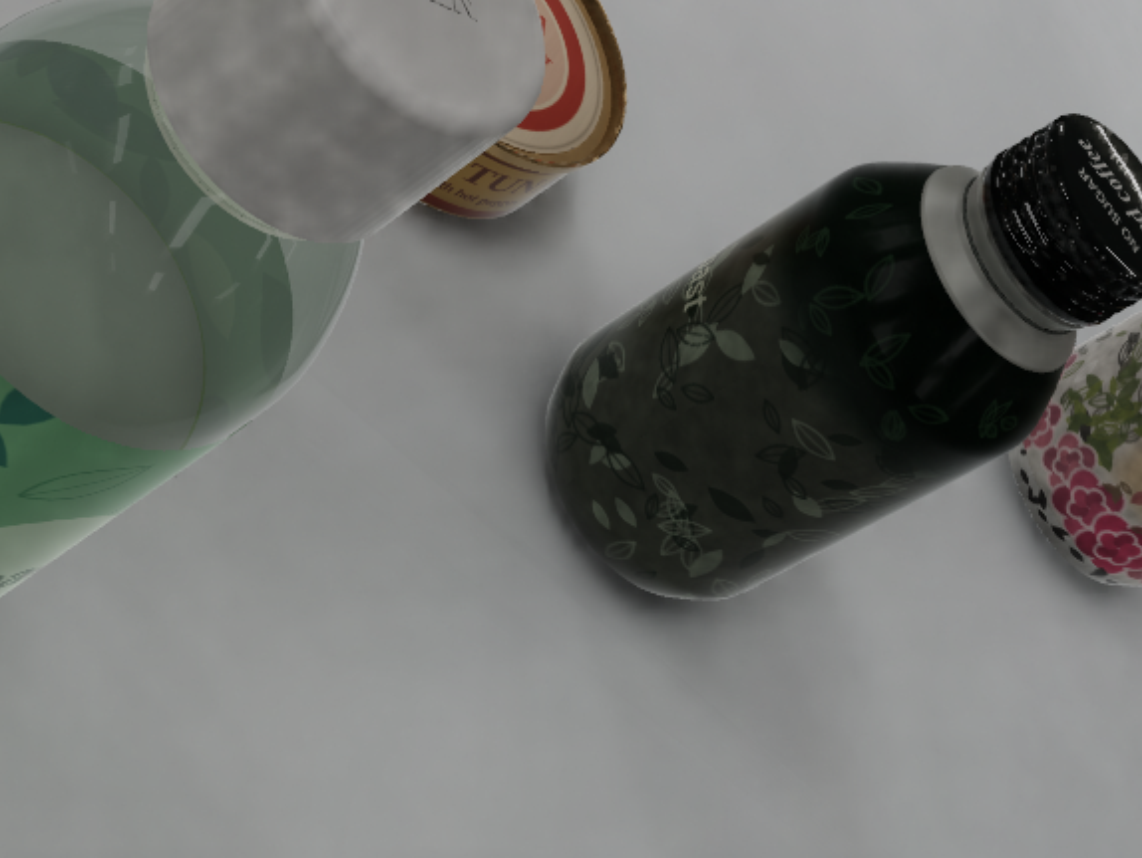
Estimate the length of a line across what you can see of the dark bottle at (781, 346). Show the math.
True span ≈ 6.3 cm
Opposite edges: (724, 249), (883, 517)
Apparent span = √((883 − 724)² + (517 − 249)²) = 312 px
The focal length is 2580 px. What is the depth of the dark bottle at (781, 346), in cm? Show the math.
Distance = focal length × true span ÷ apparent span = 2580 × 6.3 ÷ 312 = 52.1 cm
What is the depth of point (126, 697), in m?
0.450
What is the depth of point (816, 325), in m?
0.502
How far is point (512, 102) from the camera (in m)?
0.287
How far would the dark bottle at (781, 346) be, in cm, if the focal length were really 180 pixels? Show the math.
Distance = focal length × true span ÷ apparent span = 180 × 6.3 ÷ 312 = 3.6 cm
